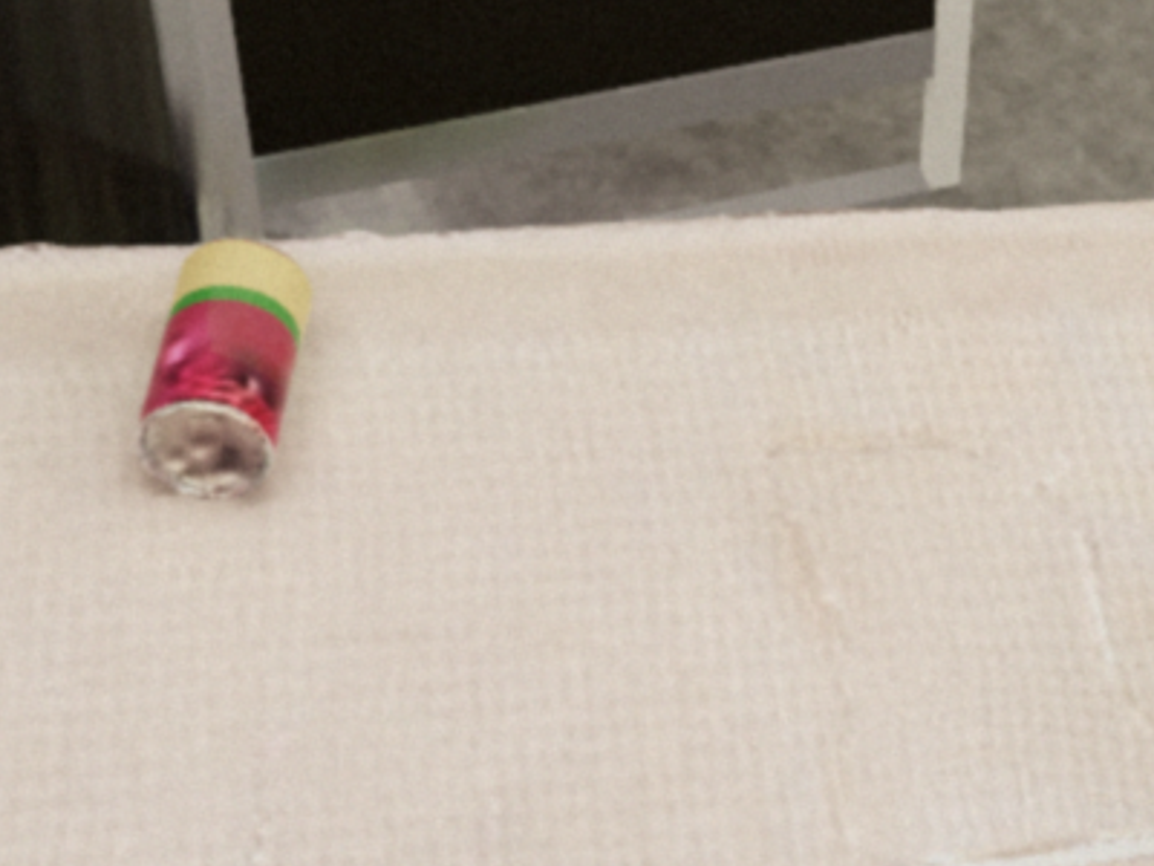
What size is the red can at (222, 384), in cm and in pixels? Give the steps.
Actual size ≈ 10.2 cm
Edge pixels: (191, 496), (264, 237)
Size in the image = √((264 − 191)² + (496 − 237)²) = 269 px
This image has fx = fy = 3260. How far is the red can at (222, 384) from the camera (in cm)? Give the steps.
Distance from the camera = focal length × actual size / size in the image = 3260 × 10.2 / 269 = 123.6 cm
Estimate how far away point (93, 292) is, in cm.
129.4
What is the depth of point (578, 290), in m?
1.322
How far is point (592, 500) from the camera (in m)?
1.243
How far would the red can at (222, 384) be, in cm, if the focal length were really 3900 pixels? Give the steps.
Distance from the camera = focal length × actual size / size in the image = 3900 × 10.2 / 269 = 147.9 cm
